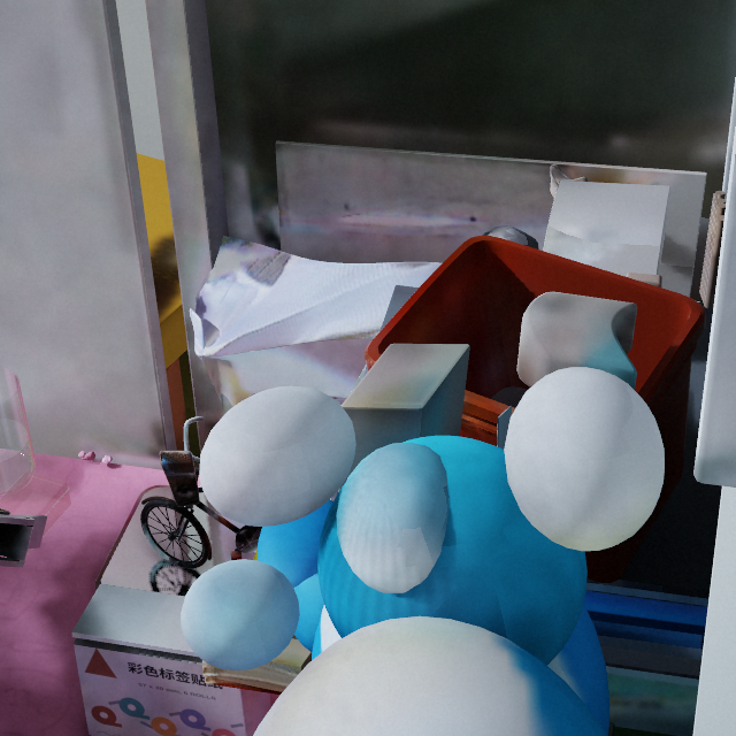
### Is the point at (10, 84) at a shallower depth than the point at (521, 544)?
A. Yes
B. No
B

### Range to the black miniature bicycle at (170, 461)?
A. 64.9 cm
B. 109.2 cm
B

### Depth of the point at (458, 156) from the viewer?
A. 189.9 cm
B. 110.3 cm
B

